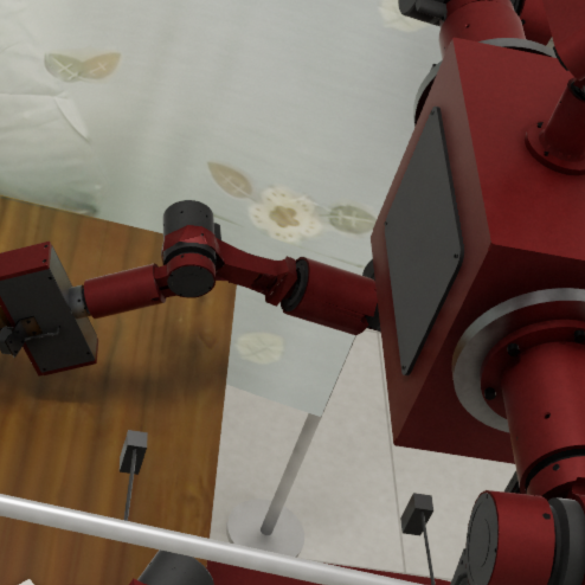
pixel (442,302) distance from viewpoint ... 4.9 ft
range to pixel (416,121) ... 5.6 ft
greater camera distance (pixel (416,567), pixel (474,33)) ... pixel (416,567)
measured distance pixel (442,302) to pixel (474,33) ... 1.3 ft
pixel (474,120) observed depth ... 5.0 ft
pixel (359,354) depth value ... 10.7 ft
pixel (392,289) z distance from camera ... 5.4 ft
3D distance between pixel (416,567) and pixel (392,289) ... 4.4 ft
